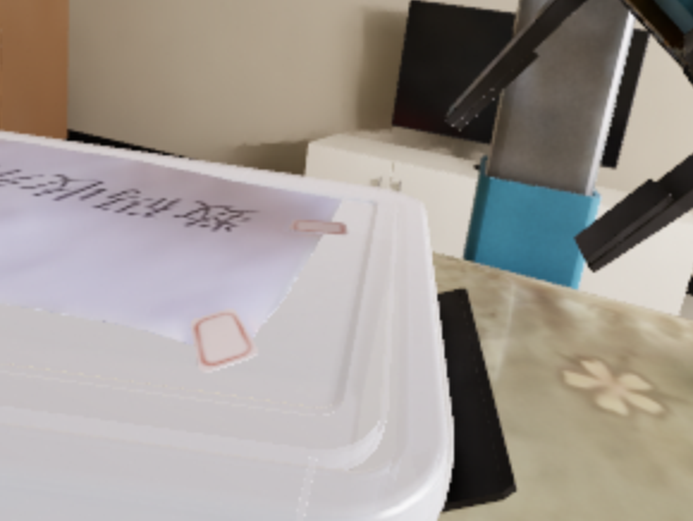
**Question:** Using depth, how far is point (610, 5) from the clear plastic lid located at (311, 333)? (in inches)
**Answer:** 20.1 in

**Question:** Estimate the depth separation of point (679, 488) relative to point (72, 307). (in inches)
**Answer:** 6.0 in

**Question:** camera to point (149, 185) distance pls
(in inches)
**Answer:** 10.3 in

